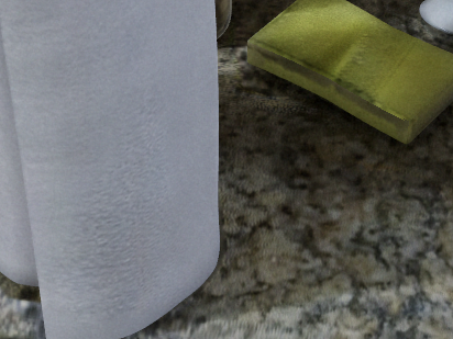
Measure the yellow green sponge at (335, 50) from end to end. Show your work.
Real span ≈ 11.7 cm
Opposite edges: (272, 19), (447, 107)
Span in pixels = √((447 − 272)² + (107 − 19)²) = 196 px
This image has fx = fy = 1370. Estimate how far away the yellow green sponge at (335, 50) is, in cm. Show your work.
Depth = focal length × real span ÷ span in pixels = 1370 × 11.7 ÷ 196 = 81.8 cm
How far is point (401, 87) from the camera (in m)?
0.781
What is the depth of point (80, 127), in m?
0.608
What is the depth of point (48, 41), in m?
0.581
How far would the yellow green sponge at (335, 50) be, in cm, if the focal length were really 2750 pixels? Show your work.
Depth = focal length × real span ÷ span in pixels = 2750 × 11.7 ÷ 196 = 164.2 cm
